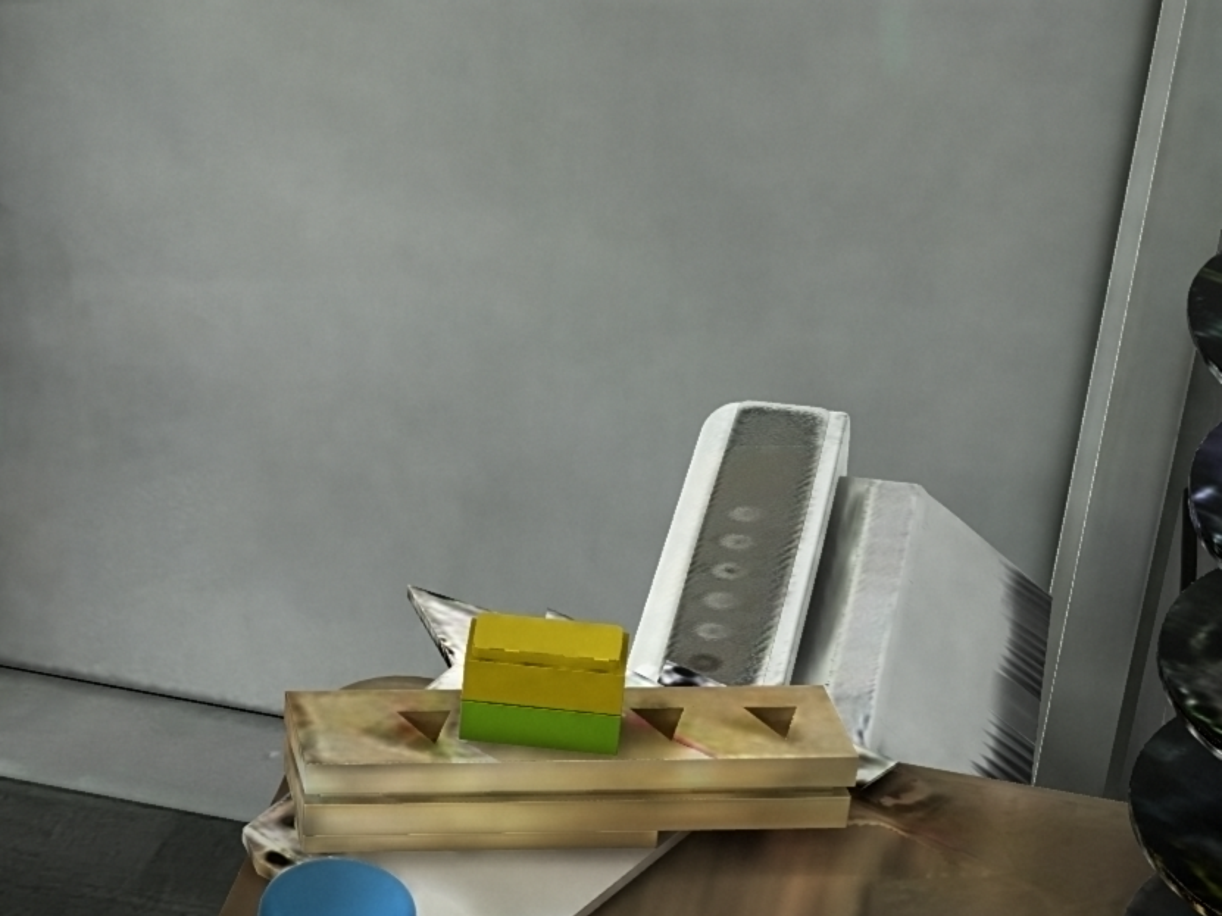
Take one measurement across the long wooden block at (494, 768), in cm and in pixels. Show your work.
Real size ≈ 23.2 cm
Edges: (285, 771), (858, 765)
Apparent size = √((858 - 285)² + (771 - 765)²) = 573 px
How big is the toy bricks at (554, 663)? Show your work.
Real size ≈ 6.4 cm
Edges: (464, 654), (626, 671)
Apparent size = √((626 - 464)² + (671 - 654)²) = 163 px
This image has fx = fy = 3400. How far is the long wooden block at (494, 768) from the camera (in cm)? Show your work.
Distance = focal length · real size / apparent size = 3400 · 23.2 / 573 = 137.7 cm
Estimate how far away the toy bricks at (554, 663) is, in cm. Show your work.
Distance = focal length · real size / apparent size = 3400 · 6.4 / 163 = 133.5 cm
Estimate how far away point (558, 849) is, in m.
1.39
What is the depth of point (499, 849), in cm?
138.2
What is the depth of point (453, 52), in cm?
238.1
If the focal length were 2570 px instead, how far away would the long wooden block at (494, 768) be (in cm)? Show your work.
Distance = focal length · real size / apparent size = 2570 · 23.2 / 573 = 104.1 cm
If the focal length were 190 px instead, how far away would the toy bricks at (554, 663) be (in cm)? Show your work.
Distance = focal length · real size / apparent size = 190 · 6.4 / 163 = 7.5 cm
